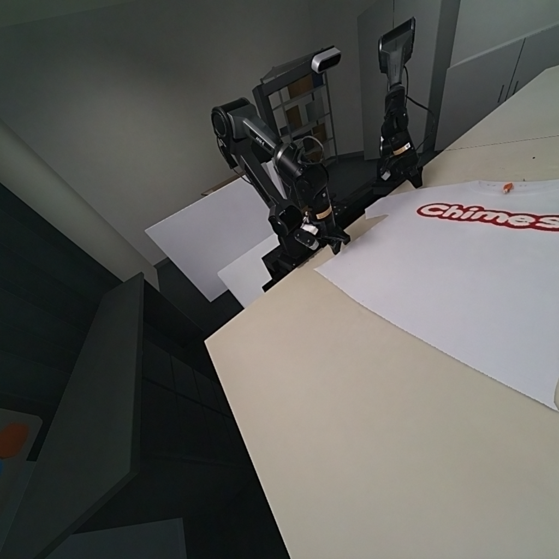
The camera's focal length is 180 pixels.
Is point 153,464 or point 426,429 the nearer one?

point 426,429

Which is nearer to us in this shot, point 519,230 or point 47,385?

point 519,230

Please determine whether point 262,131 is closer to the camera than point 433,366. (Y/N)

N

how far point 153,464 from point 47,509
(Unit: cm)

18 cm

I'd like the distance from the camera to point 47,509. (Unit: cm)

37 cm

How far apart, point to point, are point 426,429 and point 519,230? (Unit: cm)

51 cm

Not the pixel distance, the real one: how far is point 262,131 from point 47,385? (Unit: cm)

106 cm

